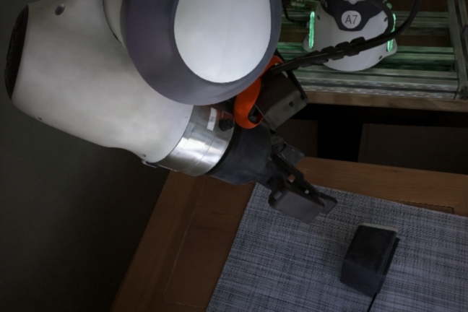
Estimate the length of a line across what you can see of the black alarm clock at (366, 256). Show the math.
True span ≈ 6.6 cm
Edges: (348, 249), (390, 265)
Apparent span = √((390 − 348)² + (265 − 249)²) = 45 px
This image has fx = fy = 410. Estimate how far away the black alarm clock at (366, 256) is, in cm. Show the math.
Distance = focal length × true span / apparent span = 410 × 6.6 / 45 = 60.1 cm
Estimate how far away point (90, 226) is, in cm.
105.9
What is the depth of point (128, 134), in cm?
32.4
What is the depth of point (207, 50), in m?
0.231
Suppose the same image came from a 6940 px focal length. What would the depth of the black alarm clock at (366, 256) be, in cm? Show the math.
Distance = focal length × true span / apparent span = 6940 × 6.6 / 45 = 1017.9 cm
